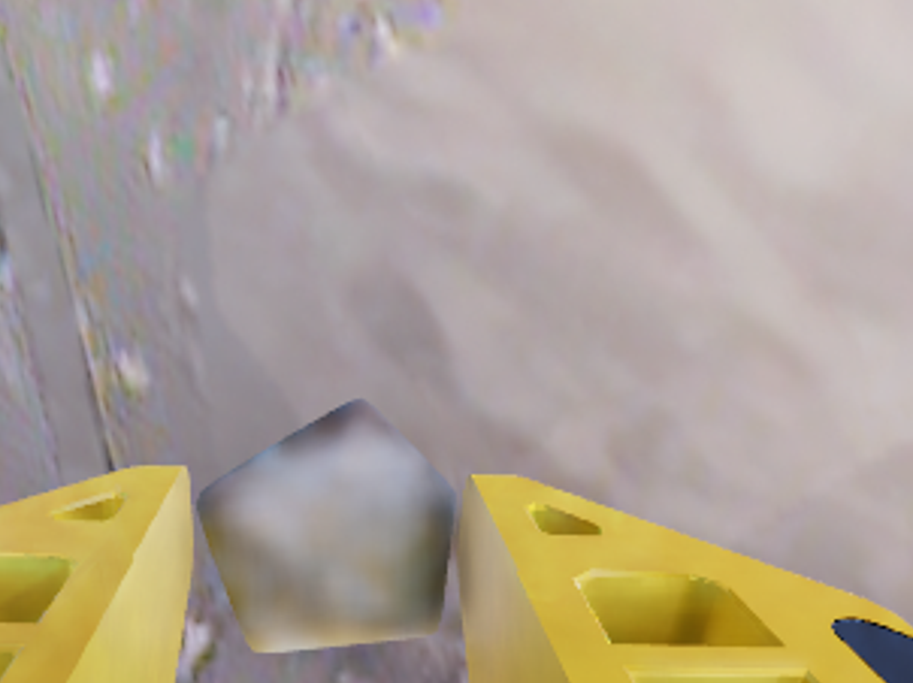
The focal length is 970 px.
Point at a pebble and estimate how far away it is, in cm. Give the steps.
Pixel: (309, 554)
Endpoints: (224, 584), (453, 492)
Span in pixels = √((453 - 224)² + (584 - 492)²) = 247 px
Physical span ≈ 2.5 cm
Depth = focal length × physical span / span in pixels = 970 × 2.5 / 247 = 9.8 cm
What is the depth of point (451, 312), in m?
0.181
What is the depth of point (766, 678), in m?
0.060
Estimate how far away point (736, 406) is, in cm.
17.1
